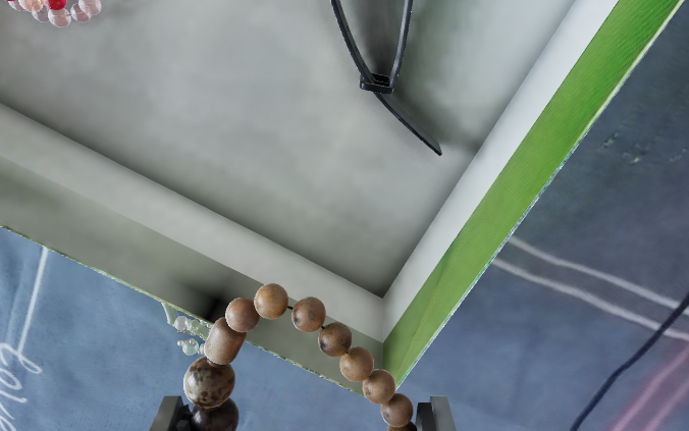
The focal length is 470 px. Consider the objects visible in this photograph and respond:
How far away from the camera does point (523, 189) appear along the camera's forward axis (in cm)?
14.7

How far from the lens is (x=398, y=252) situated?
22.3cm

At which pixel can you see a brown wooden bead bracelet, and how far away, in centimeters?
(203, 391), 9.9 centimeters

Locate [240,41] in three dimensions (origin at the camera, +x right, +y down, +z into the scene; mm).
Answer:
(-43, -71, 193)

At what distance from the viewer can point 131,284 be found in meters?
0.15

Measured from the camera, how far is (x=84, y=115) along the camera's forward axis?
205 millimetres

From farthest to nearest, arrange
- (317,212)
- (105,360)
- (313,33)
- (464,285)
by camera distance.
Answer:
(105,360)
(317,212)
(313,33)
(464,285)

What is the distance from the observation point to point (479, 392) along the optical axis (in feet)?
0.82

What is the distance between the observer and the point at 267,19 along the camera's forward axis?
7.47 inches

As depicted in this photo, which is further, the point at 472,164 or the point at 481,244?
the point at 472,164

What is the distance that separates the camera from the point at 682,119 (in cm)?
19.0

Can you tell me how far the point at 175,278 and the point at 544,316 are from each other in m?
0.17

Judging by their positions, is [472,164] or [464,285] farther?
[472,164]

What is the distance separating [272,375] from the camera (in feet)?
0.84

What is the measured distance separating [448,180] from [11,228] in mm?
163

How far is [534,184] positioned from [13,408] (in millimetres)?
300

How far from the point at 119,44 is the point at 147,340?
0.15 meters

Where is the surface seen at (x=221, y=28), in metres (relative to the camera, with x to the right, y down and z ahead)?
(-0.050, -0.076, 0.191)
